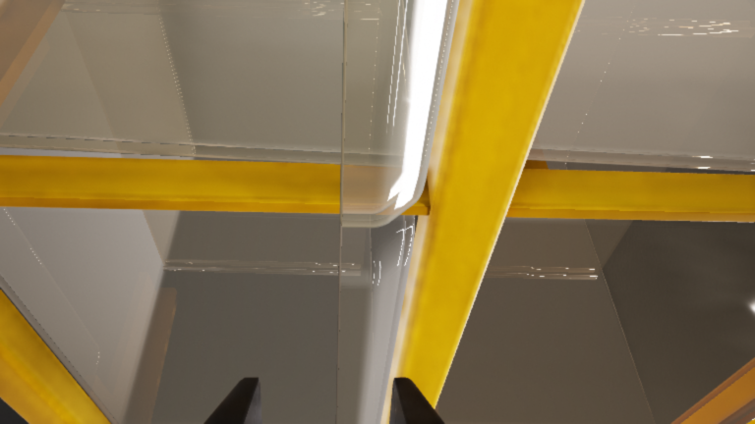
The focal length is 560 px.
How far is the spot at (31, 404) from the fingertips, broken down into sideways, up-down and forward-back? Round it. Tell me briefly. Travel 7 centimetres to the left, 2 centimetres down and 3 centimetres forward.
How far off is the spot at (55, 390) from whoever took this picture? Round it. Tell me briefly. 14 centimetres or so.
How far apart are the fingertips and the spot at (465, 293)? Round it. Tell me briefly. That's about 3 centimetres.
Is the spot at (55, 390) left or right of the gripper, and by how much? Round it. Tell me briefly. Should be 7 centimetres to the left.
